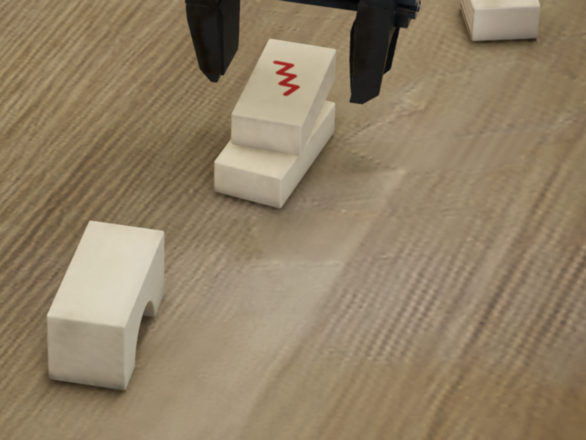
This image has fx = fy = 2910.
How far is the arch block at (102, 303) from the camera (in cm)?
109.1
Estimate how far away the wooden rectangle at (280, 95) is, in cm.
117.9
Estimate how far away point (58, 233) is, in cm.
115.2
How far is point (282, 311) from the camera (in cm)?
111.3
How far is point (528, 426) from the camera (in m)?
1.061
